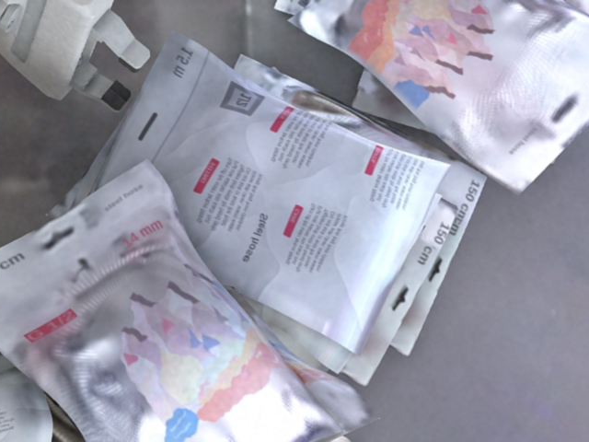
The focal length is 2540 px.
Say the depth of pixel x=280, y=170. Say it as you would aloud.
two hundred centimetres
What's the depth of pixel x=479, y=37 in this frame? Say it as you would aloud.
two hundred sixteen centimetres
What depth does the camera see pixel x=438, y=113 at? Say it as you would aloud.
two hundred thirteen centimetres
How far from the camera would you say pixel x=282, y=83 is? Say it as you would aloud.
two hundred sixteen centimetres
